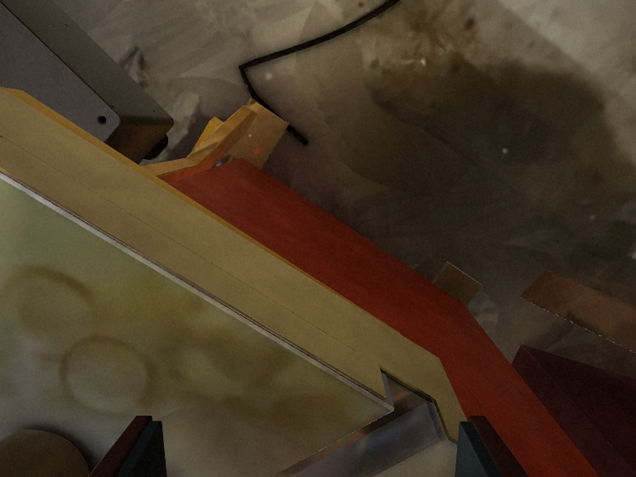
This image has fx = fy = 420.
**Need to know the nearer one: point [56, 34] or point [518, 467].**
Going with point [518, 467].

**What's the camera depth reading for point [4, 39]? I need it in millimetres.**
Somewhere near 513 millimetres.

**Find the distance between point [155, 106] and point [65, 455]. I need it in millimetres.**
I get 618 millimetres.

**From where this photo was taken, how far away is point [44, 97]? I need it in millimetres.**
I'd estimate 529 millimetres.

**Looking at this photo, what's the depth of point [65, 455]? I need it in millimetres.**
That's 176 millimetres.

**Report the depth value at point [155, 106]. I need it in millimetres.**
688 millimetres or so.

